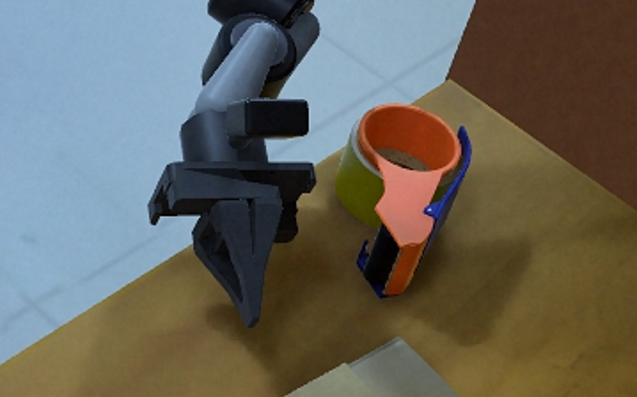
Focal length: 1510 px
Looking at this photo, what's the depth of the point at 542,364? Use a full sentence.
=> The camera depth at the point at 542,364 is 1089 mm.
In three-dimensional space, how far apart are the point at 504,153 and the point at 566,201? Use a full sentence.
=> Measured point to point, the point at 504,153 and the point at 566,201 are 66 mm apart.
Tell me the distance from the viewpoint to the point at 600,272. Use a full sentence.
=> The distance from the camera to the point at 600,272 is 1174 mm.
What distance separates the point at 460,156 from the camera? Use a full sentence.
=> The camera depth at the point at 460,156 is 1156 mm.
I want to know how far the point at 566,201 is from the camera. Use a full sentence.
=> The point at 566,201 is at a depth of 1224 mm.
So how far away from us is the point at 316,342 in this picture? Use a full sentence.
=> The point at 316,342 appears at a camera distance of 1051 mm.
